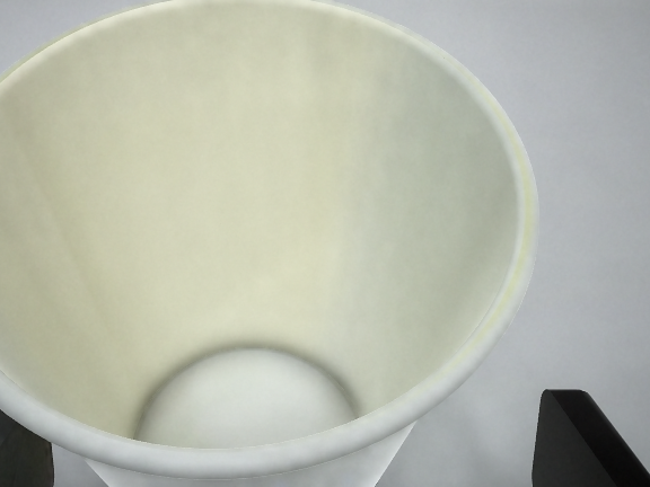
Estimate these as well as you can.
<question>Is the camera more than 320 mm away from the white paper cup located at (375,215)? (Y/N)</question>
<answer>N.</answer>
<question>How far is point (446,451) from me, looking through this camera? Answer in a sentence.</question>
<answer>It's 193 mm away.</answer>
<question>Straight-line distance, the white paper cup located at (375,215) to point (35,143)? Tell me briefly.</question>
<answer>Roughly 68 mm in a straight line.</answer>
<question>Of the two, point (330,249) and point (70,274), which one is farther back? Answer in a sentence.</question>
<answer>My answer is point (330,249).</answer>
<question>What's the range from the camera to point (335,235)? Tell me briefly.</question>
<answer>Maybe 164 mm.</answer>
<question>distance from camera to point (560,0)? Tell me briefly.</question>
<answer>328 mm, roughly.</answer>
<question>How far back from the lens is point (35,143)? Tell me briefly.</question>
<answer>Close to 122 mm.</answer>
